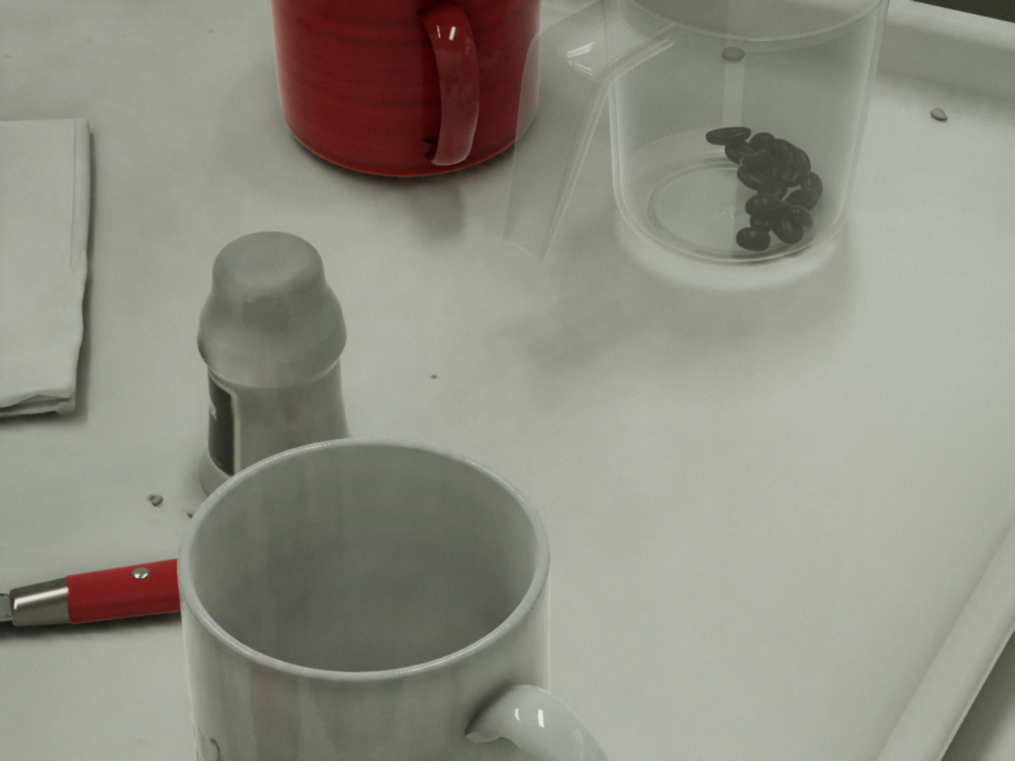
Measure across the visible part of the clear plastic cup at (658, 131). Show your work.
Real span ≈ 10.2 cm
Opposite edges: (516, 129), (864, 135)
Apparent span = √((864 - 516)² + (135 - 129)²) = 348 px
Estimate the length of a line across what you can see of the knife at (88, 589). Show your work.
Real span ≈ 1.3 cm
Opposite edges: (86, 572), (92, 621)
Apparent span = √((92 - 86)² + (621 - 572)²) = 49 px
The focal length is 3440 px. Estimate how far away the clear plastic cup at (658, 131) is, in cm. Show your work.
Depth = focal length × real span / apparent span = 3440 × 10.2 / 348 = 100.8 cm
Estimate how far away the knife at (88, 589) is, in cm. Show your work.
Depth = focal length × real span / apparent span = 3440 × 1.3 / 49 = 91.3 cm
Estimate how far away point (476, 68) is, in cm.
97.8
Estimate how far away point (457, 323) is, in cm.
97.3
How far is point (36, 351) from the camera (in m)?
0.953
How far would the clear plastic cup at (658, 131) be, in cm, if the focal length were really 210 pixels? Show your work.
Depth = focal length × real span / apparent span = 210 × 10.2 / 348 = 6.2 cm
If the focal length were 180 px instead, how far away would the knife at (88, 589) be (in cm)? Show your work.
Depth = focal length × real span / apparent span = 180 × 1.3 / 49 = 4.8 cm
